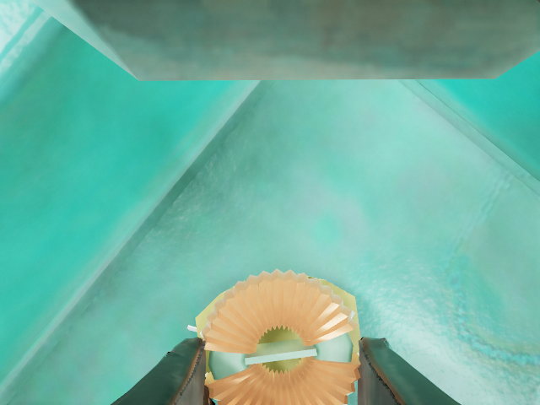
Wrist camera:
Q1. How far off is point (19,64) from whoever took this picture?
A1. 0.068 m.

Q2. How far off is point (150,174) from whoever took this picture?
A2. 0.120 m.

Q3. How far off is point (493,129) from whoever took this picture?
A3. 0.128 m.

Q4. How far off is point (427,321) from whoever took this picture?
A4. 0.135 m.

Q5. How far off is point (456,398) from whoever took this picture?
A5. 0.134 m.

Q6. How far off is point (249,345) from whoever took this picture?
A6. 0.109 m.

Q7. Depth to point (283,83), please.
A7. 0.138 m.

